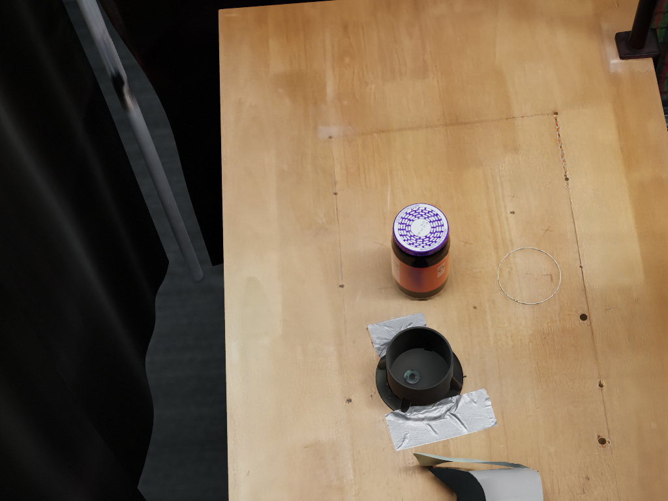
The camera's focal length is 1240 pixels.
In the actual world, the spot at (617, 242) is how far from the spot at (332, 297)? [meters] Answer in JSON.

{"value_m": 0.37}

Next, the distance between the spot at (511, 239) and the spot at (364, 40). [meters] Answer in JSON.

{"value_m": 0.37}

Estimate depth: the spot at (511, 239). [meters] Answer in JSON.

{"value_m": 1.58}

